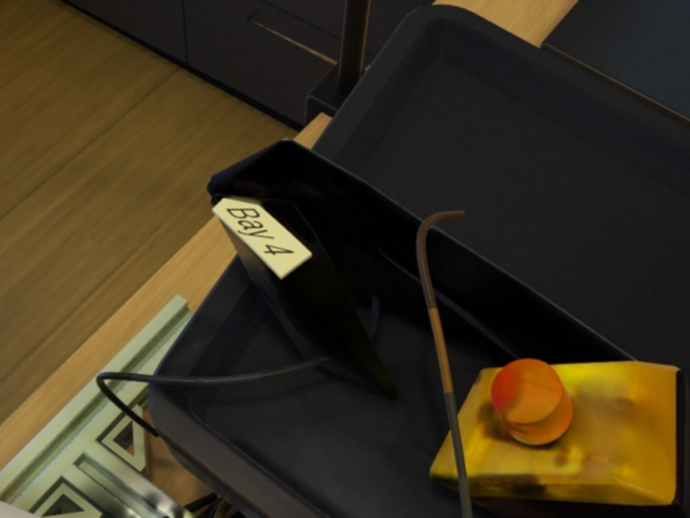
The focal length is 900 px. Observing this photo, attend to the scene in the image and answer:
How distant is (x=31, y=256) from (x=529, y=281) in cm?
148.3

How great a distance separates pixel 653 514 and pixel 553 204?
0.842 feet

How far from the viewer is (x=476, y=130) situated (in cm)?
67.9

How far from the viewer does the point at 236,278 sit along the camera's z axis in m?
0.55

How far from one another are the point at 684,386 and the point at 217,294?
0.27 meters

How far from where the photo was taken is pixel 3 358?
1730 mm

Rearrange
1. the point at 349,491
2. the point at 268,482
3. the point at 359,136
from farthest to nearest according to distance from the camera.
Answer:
1. the point at 359,136
2. the point at 349,491
3. the point at 268,482

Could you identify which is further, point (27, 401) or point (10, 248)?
point (10, 248)

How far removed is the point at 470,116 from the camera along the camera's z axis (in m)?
0.69

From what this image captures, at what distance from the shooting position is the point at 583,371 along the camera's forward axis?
479 mm

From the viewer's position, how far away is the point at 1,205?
6.359ft

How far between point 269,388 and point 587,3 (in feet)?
2.17

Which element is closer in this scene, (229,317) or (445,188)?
(229,317)

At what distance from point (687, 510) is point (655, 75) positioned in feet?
1.97

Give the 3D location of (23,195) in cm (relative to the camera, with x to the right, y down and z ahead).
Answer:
(-69.5, -13.7, 195.9)

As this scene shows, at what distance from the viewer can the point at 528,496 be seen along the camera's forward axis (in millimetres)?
468

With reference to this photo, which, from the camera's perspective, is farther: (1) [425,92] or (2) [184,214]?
(2) [184,214]

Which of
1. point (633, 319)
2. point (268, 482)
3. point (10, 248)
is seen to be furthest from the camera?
point (10, 248)

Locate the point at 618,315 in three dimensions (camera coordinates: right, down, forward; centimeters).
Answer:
(18.2, 3.7, 59.3)

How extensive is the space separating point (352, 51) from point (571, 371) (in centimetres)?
46.8

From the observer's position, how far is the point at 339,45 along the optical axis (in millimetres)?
1783

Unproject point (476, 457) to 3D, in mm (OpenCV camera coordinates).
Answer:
(69, 105, 474)

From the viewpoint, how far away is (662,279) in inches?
24.10
